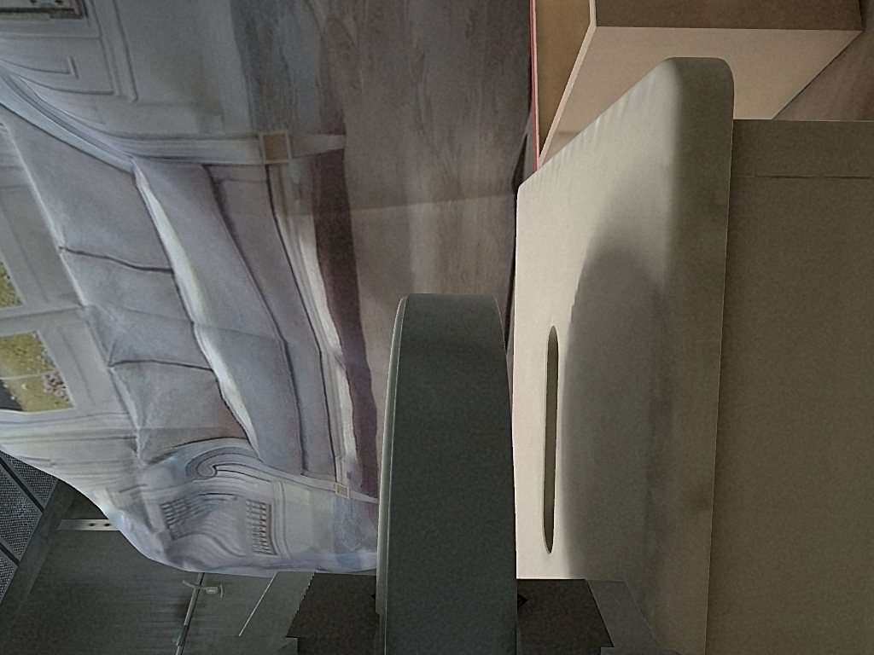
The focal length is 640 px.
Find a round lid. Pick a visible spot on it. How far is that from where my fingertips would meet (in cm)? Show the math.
Where the fingertips would meet: at (449, 620), depth ≈ 8.7 cm
Round lid: at (469, 546), depth ≈ 7.3 cm
Ahead = object depth - fingertip depth = 7.3 - 8.7 = -1.4 cm
Right of the fingertips ≈ 0.2 cm
Down from the fingertips ≈ -1.5 cm
Straight-line distance = √(ahead² + right² + down²) = √((-1.4)² + 0.2² + (-1.5)²) = 2.1 cm
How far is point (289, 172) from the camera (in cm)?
56.9
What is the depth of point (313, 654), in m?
0.068
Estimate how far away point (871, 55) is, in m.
0.208
